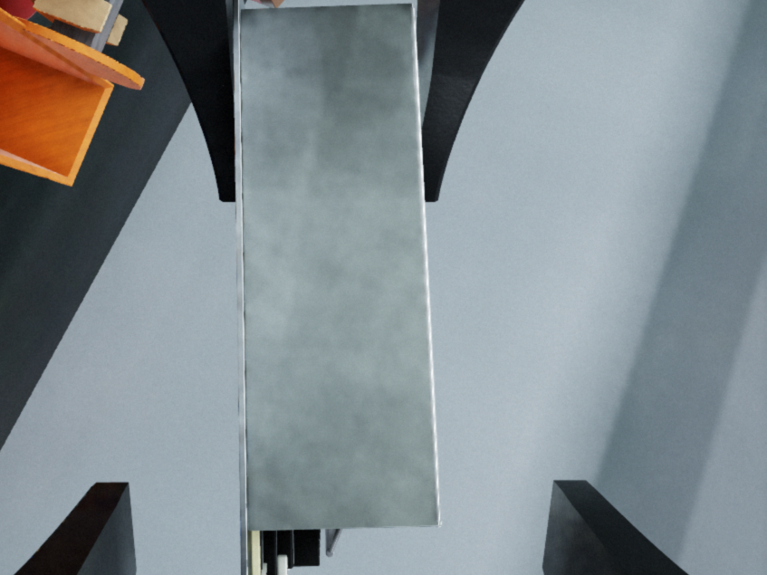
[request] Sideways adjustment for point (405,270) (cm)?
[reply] right: 1.4 cm
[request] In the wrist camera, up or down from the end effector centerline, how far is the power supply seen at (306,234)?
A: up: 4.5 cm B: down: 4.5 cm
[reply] A: up: 4.5 cm
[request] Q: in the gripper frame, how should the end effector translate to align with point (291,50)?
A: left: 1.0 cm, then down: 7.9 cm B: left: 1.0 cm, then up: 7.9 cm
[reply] B: left: 1.0 cm, then up: 7.9 cm
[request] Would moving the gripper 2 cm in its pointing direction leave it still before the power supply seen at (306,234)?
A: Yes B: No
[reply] A: Yes
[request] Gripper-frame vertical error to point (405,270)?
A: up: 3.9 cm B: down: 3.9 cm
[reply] A: up: 3.9 cm
